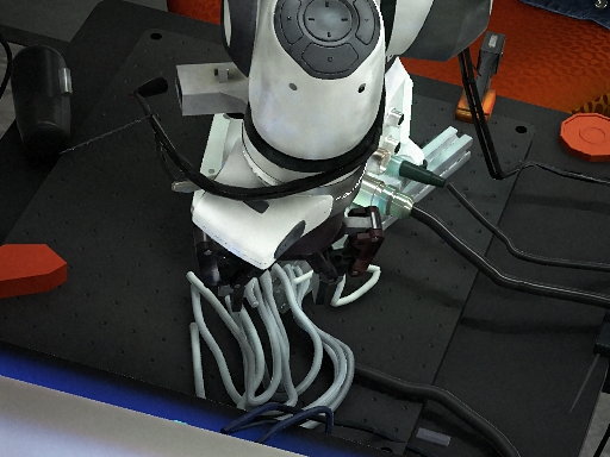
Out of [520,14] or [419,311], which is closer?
[419,311]

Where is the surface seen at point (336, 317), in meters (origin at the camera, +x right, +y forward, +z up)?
(0.026, 1.823, -0.073)

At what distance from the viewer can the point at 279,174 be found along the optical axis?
4.890 feet

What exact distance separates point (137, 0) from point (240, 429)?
1.912m

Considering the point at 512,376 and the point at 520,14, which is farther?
the point at 520,14

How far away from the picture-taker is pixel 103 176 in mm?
1937

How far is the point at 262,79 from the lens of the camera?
143.2 cm

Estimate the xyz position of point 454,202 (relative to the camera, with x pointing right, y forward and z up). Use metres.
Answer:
(0.130, 1.944, 0.022)

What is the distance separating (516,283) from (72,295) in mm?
363

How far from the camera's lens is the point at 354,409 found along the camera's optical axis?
5.723 feet

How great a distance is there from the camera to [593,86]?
2390 millimetres

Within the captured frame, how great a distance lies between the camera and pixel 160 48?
2083mm

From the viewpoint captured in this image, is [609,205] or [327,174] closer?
[327,174]

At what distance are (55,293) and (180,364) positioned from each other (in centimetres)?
13.0

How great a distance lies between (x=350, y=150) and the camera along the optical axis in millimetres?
1480

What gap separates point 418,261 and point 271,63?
19.67 inches

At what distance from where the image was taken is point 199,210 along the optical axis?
150.7 cm
